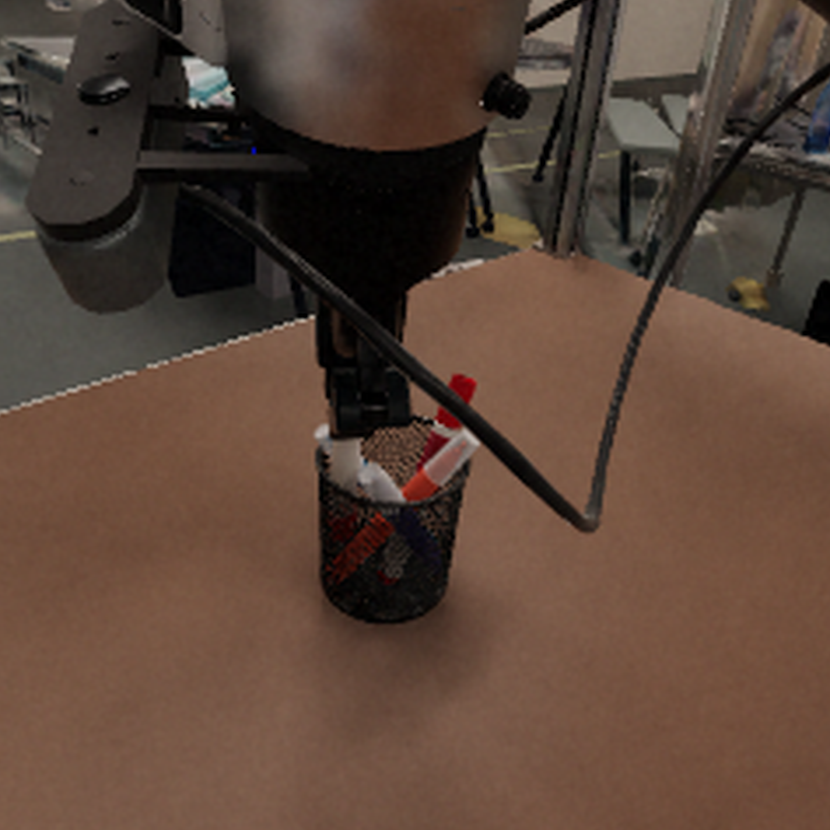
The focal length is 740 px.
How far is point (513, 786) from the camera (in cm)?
36.4
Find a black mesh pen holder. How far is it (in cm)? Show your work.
Position in the image: (341, 597)
Opposite edges: (319, 531), (454, 544)
Size in pixels = √((454 - 319)² + (544 - 531)²) = 136 px
Actual size ≈ 8.0 cm
Distance = focal length × actual size / size in pixels = 740 × 8.0 / 136 = 43.5 cm
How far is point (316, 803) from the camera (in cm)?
34.8
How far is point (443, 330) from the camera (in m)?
0.796
